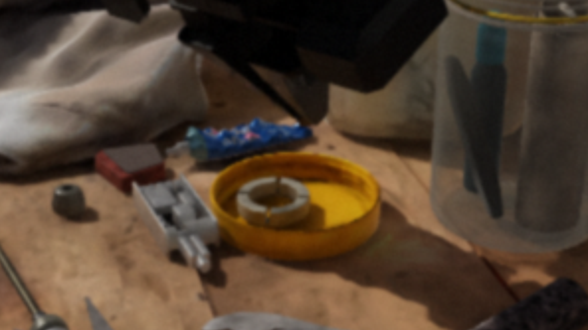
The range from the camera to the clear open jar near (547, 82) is 53.4 centimeters.
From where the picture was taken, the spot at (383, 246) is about 58.9 centimeters away.
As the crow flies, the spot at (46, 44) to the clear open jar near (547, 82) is 37.5 centimeters.
